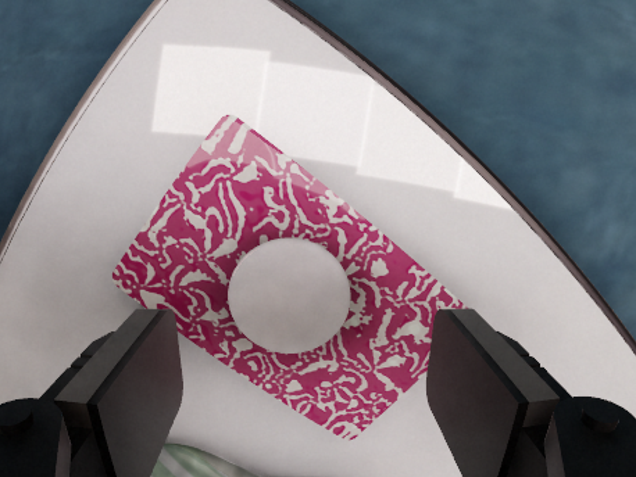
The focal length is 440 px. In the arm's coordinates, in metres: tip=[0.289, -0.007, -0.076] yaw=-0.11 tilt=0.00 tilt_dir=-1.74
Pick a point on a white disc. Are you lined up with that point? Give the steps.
White disc: pixel (285, 298)
Spot straight below the gripper: (304, 321)
Error right in the image ≈ -0.005 m
Error up in the image ≈ 0.007 m
Image right, in the arm's axes = (cos(yaw), sin(yaw)) = (cos(-0.11), sin(-0.11)) = (0.994, -0.110)
Image up, in the arm's axes = (-sin(yaw), cos(yaw)) = (0.110, 0.994)
Move = error right × image right + error up × image up = -0.005 × (0.994, -0.110) + 0.007 × (0.110, 0.994) = (-0.004, 0.008) m
Target = tip + move = (0.289, -0.007) + (-0.004, 0.008) = (0.285, 0.001) m
Length of the move = √((-0.004)² + 0.008²) = 0.009 m
Lined up (within 0.02 m)? 0.009 < 0.02, so yes
